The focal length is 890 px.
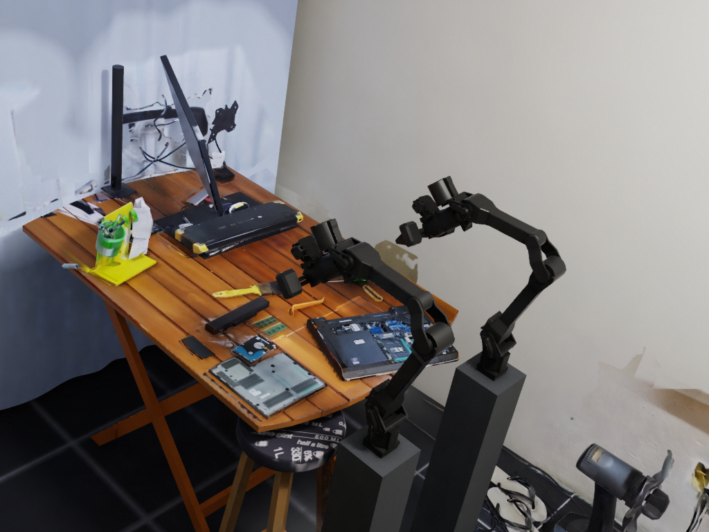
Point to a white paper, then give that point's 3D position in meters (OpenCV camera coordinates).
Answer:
(146, 220), at (-0.606, -0.132, 2.585)

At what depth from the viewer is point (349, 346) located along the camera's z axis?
2.35m

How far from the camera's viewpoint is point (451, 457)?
2524 mm

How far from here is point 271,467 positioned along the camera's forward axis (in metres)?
2.14

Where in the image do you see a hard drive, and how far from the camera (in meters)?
(258, 347), 2.324 meters

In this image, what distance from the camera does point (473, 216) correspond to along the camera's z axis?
2236mm

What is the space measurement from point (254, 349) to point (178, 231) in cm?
53.8

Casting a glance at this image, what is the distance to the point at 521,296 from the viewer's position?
2240mm

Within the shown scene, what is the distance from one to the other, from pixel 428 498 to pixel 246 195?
1156mm

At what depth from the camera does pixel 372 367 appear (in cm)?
230.6

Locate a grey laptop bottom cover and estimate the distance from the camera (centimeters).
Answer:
(277,388), 220.2 centimeters

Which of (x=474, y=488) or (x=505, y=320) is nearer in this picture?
(x=505, y=320)

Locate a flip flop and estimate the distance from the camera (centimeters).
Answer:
[522, 519], 303.3 centimeters

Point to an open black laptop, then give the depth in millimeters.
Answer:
(338, 339), 2370 millimeters

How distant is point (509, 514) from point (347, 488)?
3.661 feet

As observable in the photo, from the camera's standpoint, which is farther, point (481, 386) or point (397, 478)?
point (481, 386)

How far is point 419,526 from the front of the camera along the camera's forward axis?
2.71 m

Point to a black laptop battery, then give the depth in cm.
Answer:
(220, 326), 235.2 cm

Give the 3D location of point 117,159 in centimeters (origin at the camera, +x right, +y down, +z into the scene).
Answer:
(-75.4, -33.8, 282.3)

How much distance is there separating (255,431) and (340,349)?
317mm

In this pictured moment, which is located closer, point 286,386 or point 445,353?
point 286,386

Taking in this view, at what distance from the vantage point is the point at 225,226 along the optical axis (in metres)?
2.72

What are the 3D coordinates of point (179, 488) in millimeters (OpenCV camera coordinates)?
(-528, 671, 2682)
